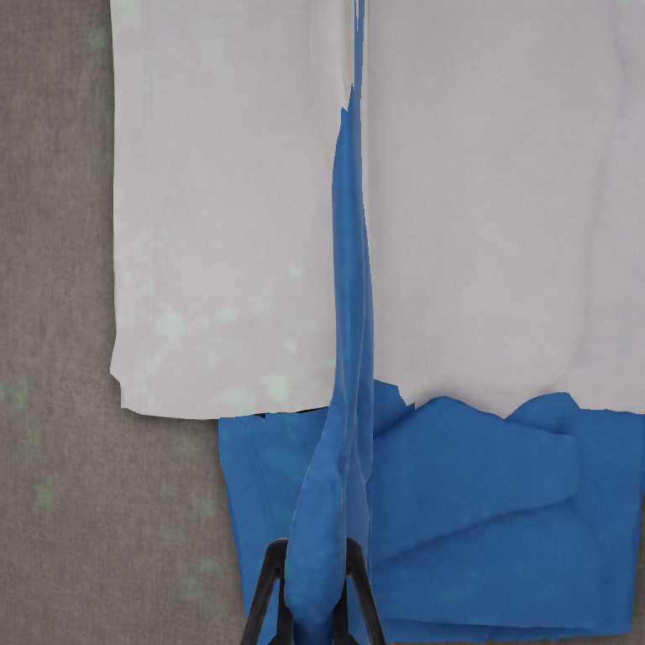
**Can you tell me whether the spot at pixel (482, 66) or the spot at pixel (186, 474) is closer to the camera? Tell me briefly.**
The nearer one is the spot at pixel (482, 66).

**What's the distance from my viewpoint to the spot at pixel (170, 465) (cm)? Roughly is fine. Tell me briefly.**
26 cm, roughly.

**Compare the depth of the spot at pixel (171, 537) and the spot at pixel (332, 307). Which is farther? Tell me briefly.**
The spot at pixel (171, 537) lies farther out.

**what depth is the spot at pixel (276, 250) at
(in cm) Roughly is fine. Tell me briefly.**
About 23 cm from the camera.

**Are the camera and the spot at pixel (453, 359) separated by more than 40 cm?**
No

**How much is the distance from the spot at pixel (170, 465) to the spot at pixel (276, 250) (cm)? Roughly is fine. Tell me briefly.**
My estimate is 10 cm.

